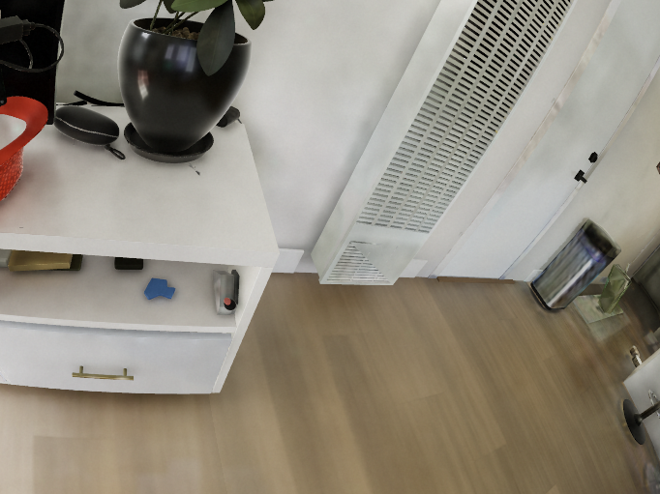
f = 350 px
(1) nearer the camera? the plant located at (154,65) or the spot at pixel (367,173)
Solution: The plant located at (154,65) is closer to the camera.
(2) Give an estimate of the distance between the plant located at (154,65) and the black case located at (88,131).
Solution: About 19.0 cm.
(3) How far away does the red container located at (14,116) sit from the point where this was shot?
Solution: Roughly 35.6 cm from the viewpoint.
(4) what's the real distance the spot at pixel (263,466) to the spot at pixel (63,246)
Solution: The distance is about 75.1 cm.
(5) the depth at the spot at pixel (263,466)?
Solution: I'd say 79.9 cm.
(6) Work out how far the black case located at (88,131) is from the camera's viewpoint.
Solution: Looks like 49.1 cm.
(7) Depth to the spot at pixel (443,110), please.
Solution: It's about 89.9 cm away.
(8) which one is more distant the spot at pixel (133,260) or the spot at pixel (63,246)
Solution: My answer is the spot at pixel (133,260).
